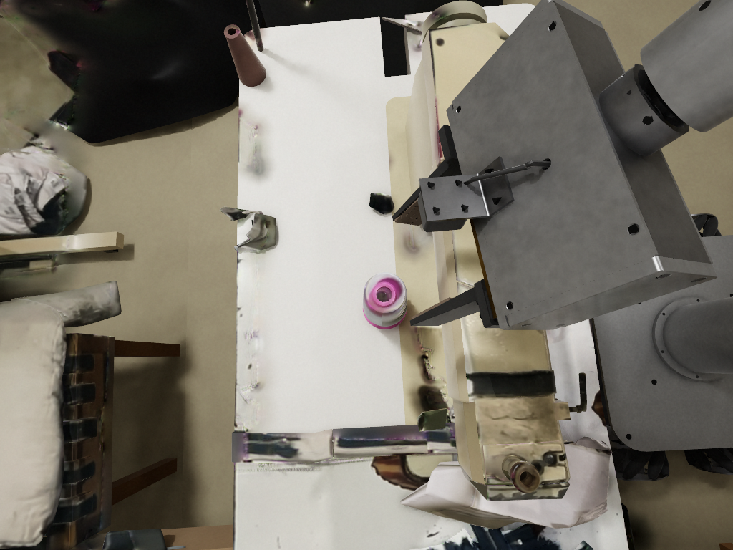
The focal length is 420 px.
Where along the depth axis is the dark grey scraps at <265, 230>, counting from the camera? 59.2 centimetres.
Where along the depth axis is the brown thread spool at <242, 52>, counting from the camera? 60.3 centimetres.
Where along the depth axis is the spot at pixel <56, 219>, counting from the camera? 136.5 centimetres.
Where along the depth axis is the spot at pixel <614, 243>, counting from the camera? 16.7 centimetres.
